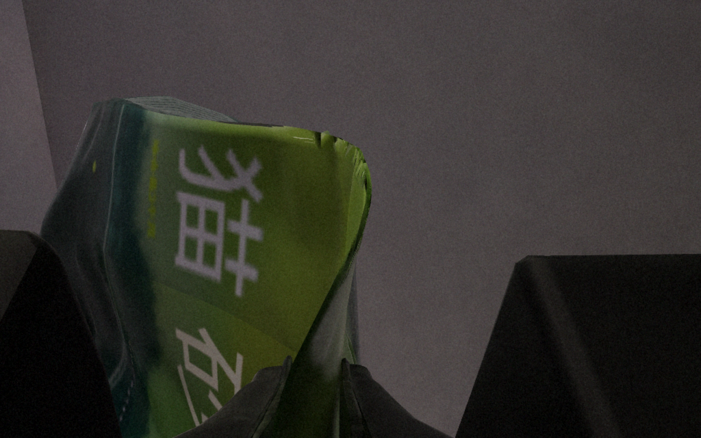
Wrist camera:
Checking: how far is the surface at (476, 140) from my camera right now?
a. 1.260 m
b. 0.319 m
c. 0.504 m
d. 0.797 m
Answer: c. 0.504 m
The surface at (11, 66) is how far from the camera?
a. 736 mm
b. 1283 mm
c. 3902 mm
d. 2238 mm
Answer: a. 736 mm
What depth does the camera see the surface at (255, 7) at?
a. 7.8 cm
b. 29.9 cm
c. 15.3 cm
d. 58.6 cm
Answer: d. 58.6 cm
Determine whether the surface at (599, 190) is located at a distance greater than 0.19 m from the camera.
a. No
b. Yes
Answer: b. Yes
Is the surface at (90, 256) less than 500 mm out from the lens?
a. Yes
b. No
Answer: a. Yes
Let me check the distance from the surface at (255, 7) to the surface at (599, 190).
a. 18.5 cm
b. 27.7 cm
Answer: b. 27.7 cm
